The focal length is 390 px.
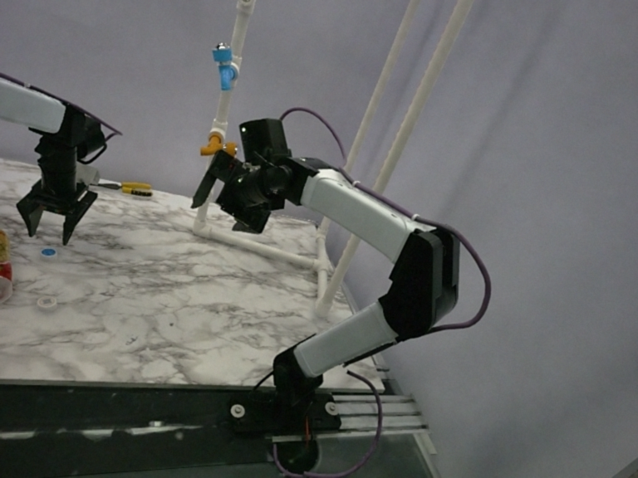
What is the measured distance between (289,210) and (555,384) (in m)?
0.988

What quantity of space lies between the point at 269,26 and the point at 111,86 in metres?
0.454

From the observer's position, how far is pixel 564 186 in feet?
2.035

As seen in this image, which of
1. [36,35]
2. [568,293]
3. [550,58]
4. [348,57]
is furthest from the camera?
[348,57]

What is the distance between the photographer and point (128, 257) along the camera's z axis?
2.952 feet

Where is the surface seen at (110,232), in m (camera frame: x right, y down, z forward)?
(-0.513, -0.015, 0.951)

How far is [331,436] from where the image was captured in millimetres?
701

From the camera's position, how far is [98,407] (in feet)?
1.946

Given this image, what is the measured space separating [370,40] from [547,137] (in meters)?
0.675

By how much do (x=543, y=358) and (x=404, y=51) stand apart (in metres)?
0.897

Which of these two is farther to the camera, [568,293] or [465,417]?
[465,417]

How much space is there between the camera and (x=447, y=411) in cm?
76.6

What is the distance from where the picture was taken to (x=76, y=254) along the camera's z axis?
850 millimetres

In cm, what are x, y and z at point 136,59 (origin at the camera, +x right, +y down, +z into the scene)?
(-47.8, -47.1, 101.5)

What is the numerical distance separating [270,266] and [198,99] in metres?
0.521

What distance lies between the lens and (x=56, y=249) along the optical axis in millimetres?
840

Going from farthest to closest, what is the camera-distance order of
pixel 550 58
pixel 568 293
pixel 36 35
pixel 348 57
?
pixel 348 57 > pixel 36 35 > pixel 550 58 > pixel 568 293

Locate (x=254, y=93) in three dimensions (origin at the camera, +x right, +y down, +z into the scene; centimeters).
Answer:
(-19.0, -42.9, 113.9)

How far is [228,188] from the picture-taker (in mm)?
676

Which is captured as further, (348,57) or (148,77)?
(348,57)

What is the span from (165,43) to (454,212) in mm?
847

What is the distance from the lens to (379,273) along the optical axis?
1.057m

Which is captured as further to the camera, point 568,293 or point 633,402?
point 568,293
